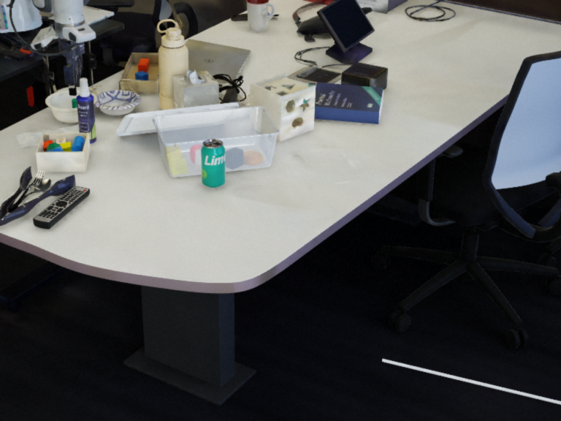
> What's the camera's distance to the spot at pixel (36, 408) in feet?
About 10.4 ft.
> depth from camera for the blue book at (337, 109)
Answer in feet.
About 10.5 ft.
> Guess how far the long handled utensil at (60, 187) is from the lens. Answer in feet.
About 9.0 ft.
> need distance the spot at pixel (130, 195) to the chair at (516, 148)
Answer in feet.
About 4.0 ft.
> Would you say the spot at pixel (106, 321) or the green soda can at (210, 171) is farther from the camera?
The spot at pixel (106, 321).
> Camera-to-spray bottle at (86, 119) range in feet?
About 9.9 ft.
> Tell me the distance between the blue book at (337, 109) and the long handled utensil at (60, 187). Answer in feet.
About 3.0 ft.
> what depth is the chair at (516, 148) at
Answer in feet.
About 10.6 ft.
